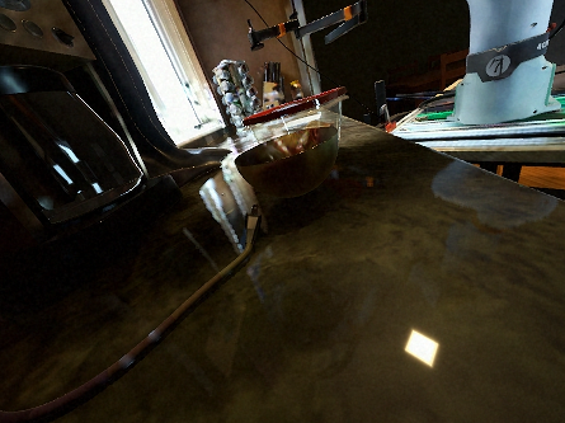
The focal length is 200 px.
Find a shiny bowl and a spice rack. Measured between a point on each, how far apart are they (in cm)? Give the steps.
Shiny bowl: pixel (307, 164), depth ≈ 18.7 cm
Spice rack: pixel (236, 100), depth ≈ 114.5 cm
Gap in the image plane ≈ 60.7 cm
Depth gap = 114.5 - 18.7 = 95.8 cm
Straight-line distance = √(gap in the image plane² + depth gap²) = √(60.7² + 95.8²) = 113.4 cm
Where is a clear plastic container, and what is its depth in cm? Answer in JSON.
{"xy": [315, 117], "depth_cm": 27.4}
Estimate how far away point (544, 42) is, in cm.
37.2
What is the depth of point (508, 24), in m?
0.37
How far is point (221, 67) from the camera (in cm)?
108.8
